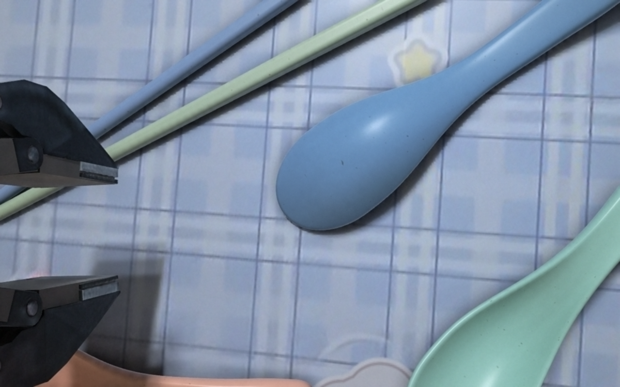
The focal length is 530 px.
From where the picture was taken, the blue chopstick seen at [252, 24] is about 20.3 cm away.
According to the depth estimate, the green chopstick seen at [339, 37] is 19.7 cm from the camera.
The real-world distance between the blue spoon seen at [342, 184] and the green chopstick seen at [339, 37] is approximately 5.7 cm.
